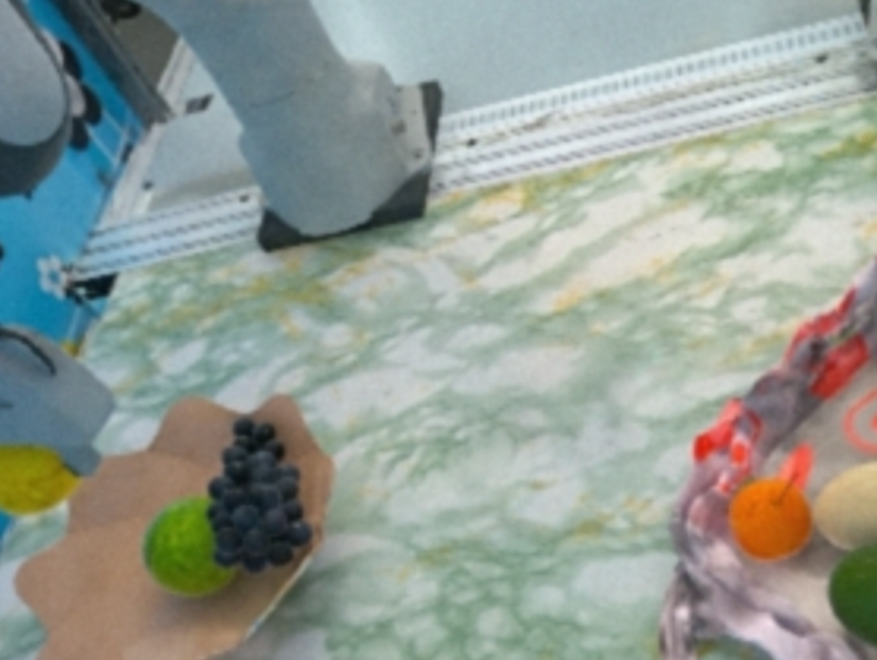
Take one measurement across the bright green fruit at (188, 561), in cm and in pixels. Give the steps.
Actual size ≈ 7.0 cm
Opposite edges: (167, 506), (201, 596)
Apparent size = √((201 - 167)² + (596 - 506)²) = 96 px
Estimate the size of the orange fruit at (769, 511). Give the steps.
Actual size ≈ 5.1 cm
Opposite edges: (769, 480), (769, 562)
Apparent size = 562 - 480 = 82 px
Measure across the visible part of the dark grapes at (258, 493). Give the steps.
Actual size ≈ 6.2 cm
Opposite edges: (211, 501), (299, 488)
Apparent size = √((299 - 211)² + (501 - 488)²) = 89 px
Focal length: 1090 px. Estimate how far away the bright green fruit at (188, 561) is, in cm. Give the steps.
Distance from the camera = focal length × actual size / apparent size = 1090 × 7.0 / 96 = 79.5 cm
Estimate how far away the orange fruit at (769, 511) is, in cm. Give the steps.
Distance from the camera = focal length × actual size / apparent size = 1090 × 5.1 / 82 = 67.8 cm
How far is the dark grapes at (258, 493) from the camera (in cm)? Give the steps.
Distance from the camera = focal length × actual size / apparent size = 1090 × 6.2 / 89 = 75.9 cm
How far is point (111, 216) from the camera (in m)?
1.239
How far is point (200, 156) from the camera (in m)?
1.241
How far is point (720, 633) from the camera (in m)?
0.683
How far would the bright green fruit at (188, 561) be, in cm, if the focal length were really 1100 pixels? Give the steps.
Distance from the camera = focal length × actual size / apparent size = 1100 × 7.0 / 96 = 80.2 cm
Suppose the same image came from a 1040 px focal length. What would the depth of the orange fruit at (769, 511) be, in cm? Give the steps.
Distance from the camera = focal length × actual size / apparent size = 1040 × 5.1 / 82 = 64.7 cm
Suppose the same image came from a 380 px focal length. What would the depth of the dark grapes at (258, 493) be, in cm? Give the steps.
Distance from the camera = focal length × actual size / apparent size = 380 × 6.2 / 89 = 26.5 cm
